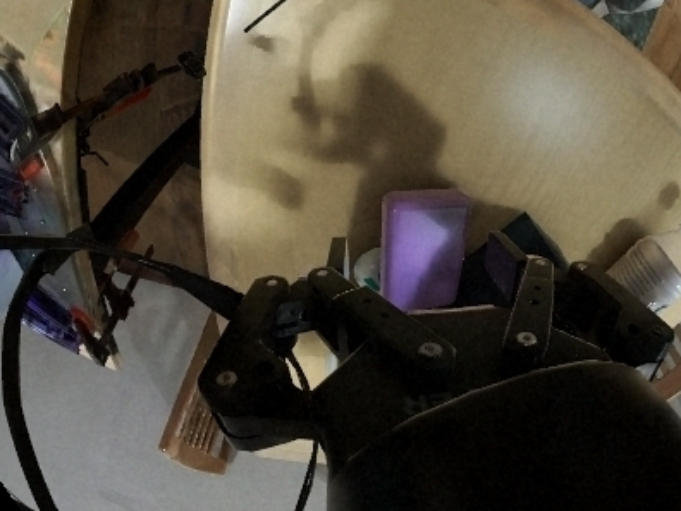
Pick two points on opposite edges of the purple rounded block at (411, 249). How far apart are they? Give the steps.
Real size ≈ 4.9 cm
Endpoints: (382, 248), (464, 251)
Apparent size = √((464 − 382)² + (251 − 248)²) = 82 px
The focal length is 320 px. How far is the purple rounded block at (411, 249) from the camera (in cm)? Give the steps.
Distance from the camera = focal length × real size / apparent size = 320 × 4.9 / 82 = 19.1 cm
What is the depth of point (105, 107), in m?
0.191
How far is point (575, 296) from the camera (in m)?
0.116
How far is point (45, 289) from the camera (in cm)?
24.3
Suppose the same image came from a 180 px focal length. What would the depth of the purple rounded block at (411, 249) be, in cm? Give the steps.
Distance from the camera = focal length × real size / apparent size = 180 × 4.9 / 82 = 10.8 cm
